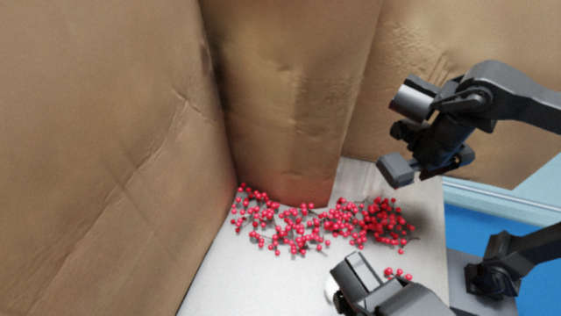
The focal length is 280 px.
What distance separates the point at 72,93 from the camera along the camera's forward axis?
262 millimetres

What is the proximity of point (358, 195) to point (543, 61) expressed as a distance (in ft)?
1.566

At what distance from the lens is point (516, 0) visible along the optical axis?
0.465 m

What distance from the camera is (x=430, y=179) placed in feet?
2.703

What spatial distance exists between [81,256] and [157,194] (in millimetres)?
128

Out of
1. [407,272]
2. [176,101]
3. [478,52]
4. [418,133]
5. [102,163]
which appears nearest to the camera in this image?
[102,163]

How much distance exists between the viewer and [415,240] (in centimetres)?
70.1

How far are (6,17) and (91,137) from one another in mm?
122

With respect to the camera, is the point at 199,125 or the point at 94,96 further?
the point at 199,125

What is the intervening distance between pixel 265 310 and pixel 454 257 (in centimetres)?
47.1

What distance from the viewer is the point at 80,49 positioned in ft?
0.848

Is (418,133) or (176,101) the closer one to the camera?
(176,101)

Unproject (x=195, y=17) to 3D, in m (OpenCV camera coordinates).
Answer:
(-0.133, -0.219, 0.434)

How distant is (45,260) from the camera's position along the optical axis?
0.278 m

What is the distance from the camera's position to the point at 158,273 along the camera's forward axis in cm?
49.0

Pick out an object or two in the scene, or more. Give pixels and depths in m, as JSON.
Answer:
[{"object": "berry spray", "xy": [269, 214], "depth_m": 0.684}]

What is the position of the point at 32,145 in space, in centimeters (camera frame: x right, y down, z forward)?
(-21.4, -1.1, 24.0)

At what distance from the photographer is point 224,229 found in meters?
0.722
